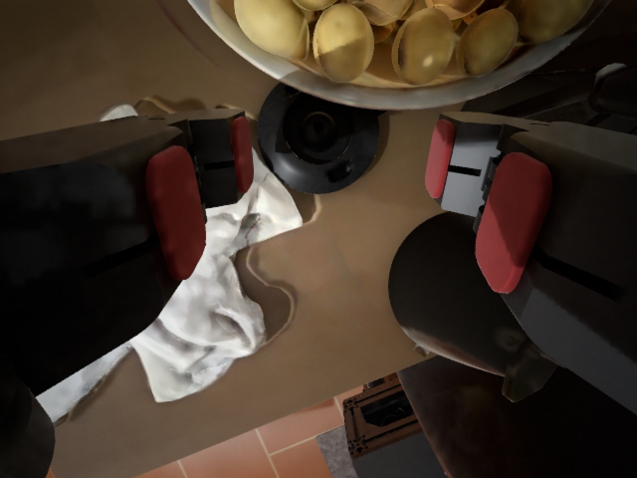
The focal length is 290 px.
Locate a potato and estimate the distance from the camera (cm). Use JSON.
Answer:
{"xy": [416, 38], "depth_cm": 15.9}

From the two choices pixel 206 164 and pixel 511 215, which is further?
pixel 206 164

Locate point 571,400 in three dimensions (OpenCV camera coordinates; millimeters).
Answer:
(413, 264, 477)

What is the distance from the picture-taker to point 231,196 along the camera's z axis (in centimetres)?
13.7

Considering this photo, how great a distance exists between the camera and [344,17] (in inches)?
6.03

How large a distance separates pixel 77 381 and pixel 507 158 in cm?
29.7

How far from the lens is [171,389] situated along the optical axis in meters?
0.219

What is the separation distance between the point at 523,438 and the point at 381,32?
600mm

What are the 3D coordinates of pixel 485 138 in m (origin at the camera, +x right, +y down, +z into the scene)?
(0.065, -0.039, 0.115)

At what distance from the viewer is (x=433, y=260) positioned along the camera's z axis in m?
0.191

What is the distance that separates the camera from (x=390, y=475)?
1.847 ft

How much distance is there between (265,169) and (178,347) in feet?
0.454

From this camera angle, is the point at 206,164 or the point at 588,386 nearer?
the point at 206,164

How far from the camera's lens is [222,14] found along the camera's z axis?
0.176 m

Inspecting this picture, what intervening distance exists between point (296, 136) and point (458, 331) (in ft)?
0.528

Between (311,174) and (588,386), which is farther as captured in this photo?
(588,386)

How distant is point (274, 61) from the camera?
0.178 metres

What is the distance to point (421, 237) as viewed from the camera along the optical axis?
211 millimetres
